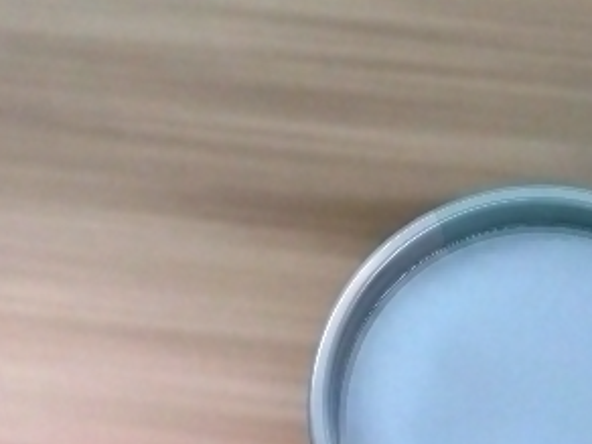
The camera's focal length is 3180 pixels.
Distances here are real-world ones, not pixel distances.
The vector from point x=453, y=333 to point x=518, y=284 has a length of 12 millimetres.
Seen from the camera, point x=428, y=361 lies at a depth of 447 millimetres.
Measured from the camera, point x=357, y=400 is 446 millimetres away.
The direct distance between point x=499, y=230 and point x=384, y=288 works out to 19 millimetres.
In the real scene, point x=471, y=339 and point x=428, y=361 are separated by 7 millimetres, point to point.
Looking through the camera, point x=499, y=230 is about 453 millimetres away.
